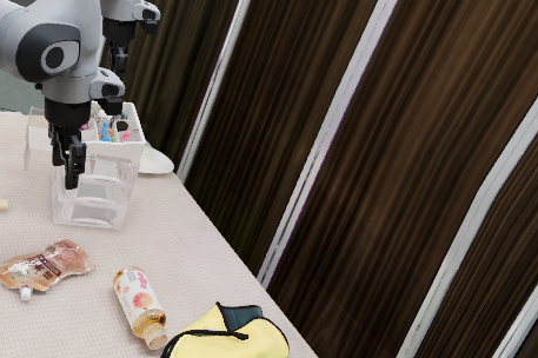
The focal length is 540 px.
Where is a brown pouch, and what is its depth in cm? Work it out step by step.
Pixel: (51, 258)
Opposite edges: (4, 283), (85, 251)
Size in the image = √((85 - 4)² + (283 - 251)²) = 87 px
Actual size ≈ 18.4 cm
Distance = focal length × actual size / size in the image = 540 × 18.4 / 87 = 114.2 cm
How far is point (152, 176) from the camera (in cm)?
158.0
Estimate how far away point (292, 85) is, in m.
1.677
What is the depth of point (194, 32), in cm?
185.0
